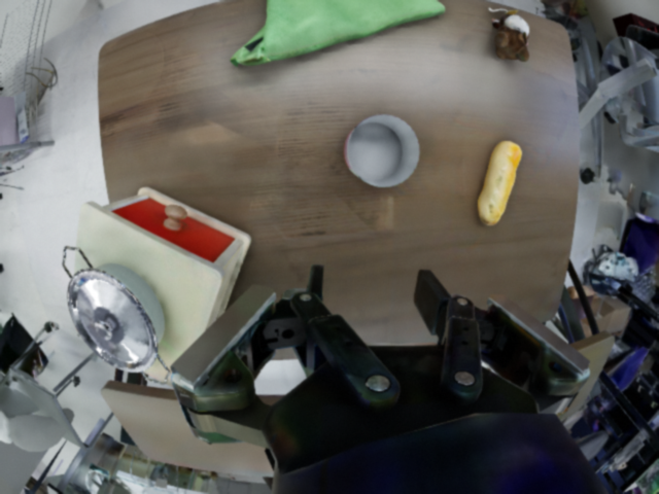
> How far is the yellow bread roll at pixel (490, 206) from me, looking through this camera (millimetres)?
287
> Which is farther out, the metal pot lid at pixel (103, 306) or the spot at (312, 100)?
spot at (312, 100)
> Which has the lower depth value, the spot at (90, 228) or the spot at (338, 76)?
spot at (90, 228)
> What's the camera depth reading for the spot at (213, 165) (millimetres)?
288
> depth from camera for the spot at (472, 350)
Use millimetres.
83
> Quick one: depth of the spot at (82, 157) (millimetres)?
922
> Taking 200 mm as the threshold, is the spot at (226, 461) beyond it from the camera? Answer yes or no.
yes
